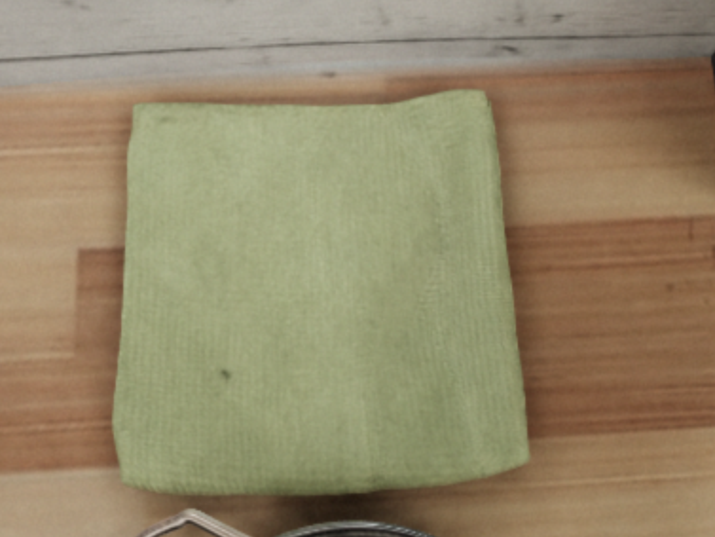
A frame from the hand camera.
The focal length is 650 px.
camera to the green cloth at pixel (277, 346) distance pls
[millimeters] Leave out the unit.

176

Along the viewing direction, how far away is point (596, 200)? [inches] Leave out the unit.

7.3

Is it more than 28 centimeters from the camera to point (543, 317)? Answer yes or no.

no

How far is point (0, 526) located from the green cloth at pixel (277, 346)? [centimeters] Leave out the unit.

8.5

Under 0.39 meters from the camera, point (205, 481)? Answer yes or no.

yes

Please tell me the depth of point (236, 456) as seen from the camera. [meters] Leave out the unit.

0.170

